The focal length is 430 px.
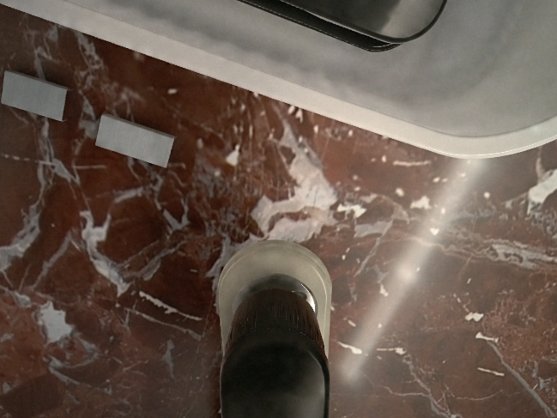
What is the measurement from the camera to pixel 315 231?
0.647 ft

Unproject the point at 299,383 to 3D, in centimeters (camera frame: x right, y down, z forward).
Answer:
(0.5, 4.2, 10.4)

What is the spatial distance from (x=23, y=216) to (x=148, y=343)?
8.2 cm

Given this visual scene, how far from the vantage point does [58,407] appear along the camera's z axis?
0.221 metres

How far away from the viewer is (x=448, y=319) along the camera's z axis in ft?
0.696

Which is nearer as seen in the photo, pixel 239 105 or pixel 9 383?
pixel 239 105

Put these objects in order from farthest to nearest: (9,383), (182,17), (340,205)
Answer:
(9,383)
(340,205)
(182,17)

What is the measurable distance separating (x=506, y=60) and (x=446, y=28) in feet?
0.086

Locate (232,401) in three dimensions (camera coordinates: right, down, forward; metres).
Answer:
(-0.011, 0.047, 0.105)

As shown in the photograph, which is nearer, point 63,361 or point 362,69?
point 362,69

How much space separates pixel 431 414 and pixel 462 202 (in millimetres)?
119

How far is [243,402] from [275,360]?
0.045ft

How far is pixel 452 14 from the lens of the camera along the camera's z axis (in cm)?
16.9

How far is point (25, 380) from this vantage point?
0.216 m

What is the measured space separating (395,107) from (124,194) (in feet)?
0.392

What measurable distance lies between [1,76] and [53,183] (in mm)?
46

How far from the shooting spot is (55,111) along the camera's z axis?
0.173 meters

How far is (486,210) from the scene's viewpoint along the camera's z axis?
196mm

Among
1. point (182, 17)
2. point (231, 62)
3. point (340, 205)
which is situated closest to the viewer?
point (231, 62)

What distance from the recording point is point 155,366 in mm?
215

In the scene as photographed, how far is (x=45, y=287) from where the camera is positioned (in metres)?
0.202

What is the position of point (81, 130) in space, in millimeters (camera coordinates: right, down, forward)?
(-82, -33, 182)

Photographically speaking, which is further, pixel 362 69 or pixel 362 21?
pixel 362 69
